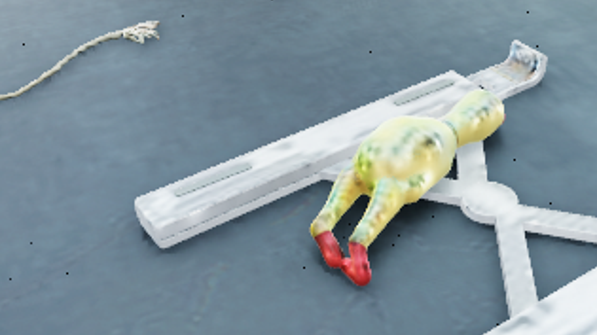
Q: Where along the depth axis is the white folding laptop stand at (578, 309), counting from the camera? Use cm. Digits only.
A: 36.3
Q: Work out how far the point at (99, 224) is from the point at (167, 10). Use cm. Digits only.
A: 25.1
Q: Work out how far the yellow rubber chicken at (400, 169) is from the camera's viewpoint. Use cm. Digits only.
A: 42.0
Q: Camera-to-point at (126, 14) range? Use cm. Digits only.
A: 64.9
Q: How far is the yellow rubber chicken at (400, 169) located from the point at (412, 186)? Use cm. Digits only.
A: 1.0
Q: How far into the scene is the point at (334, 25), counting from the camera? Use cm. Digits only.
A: 61.9
